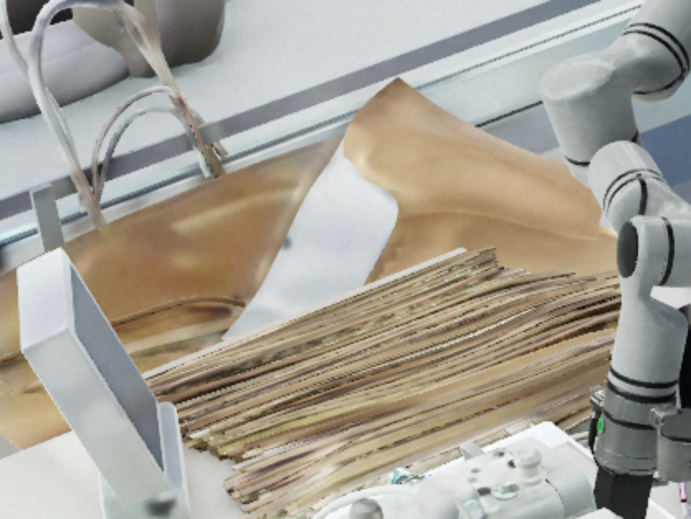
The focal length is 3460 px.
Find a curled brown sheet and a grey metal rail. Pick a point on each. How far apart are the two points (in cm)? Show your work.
Curled brown sheet: pixel (442, 144), depth ≈ 368.9 cm
Grey metal rail: pixel (412, 55), depth ≈ 376.1 cm
Offset in the image plane ≈ 10.8 cm
Depth offset = 376.1 - 368.9 = 7.2 cm
Distance = √(offset in the image plane² + depth offset²) = √(10.8² + 7.2²) = 13.0 cm
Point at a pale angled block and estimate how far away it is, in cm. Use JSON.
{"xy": [65, 318], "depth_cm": 303.3}
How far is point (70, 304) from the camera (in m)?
3.066
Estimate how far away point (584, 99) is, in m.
2.917
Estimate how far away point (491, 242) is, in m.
3.680
